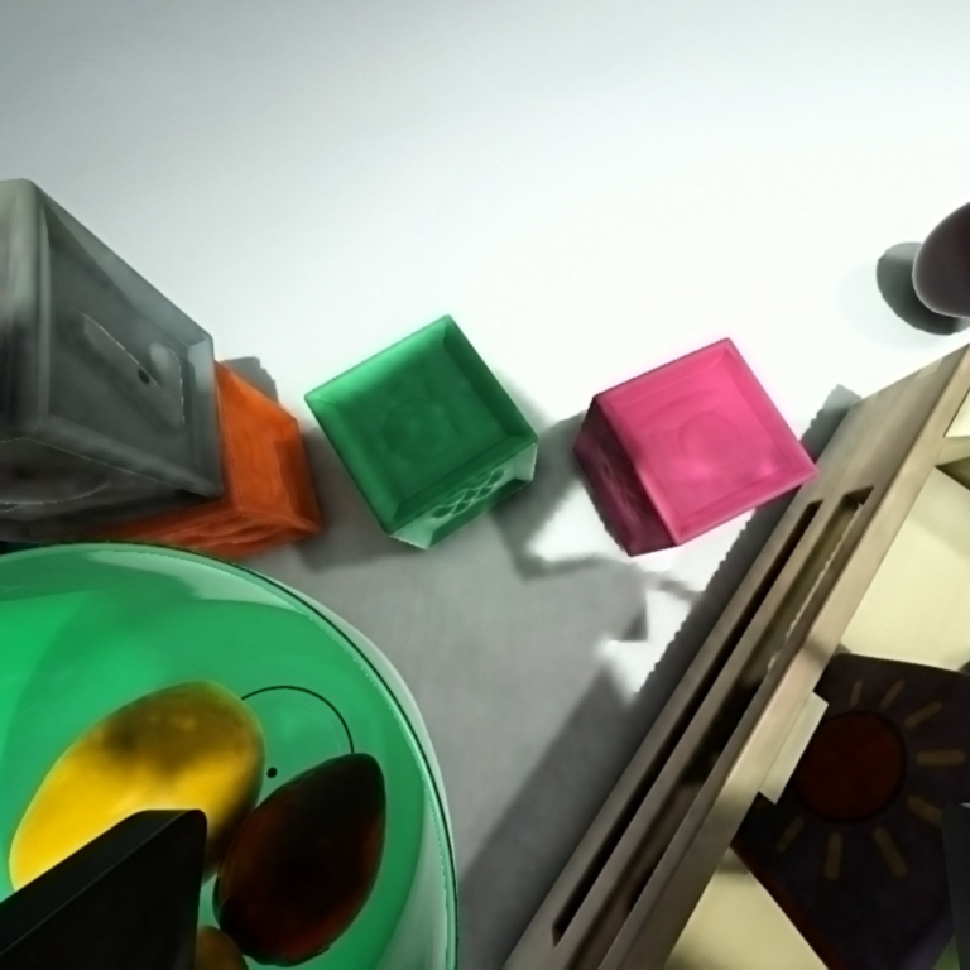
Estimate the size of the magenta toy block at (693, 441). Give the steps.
Actual span ≈ 7.4 cm
Edges: (594, 492), (772, 401)
Span in pixels = √((772 − 594)² + (492 − 401)²) = 200 px
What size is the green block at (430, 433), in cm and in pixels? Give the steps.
Actual span ≈ 7.3 cm
Edges: (380, 351), (479, 515)
Span in pixels = √((479 − 380)² + (515 − 351)²) = 192 px
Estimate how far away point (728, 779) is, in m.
0.109
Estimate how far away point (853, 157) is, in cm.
23.0
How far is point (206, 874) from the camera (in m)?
0.118
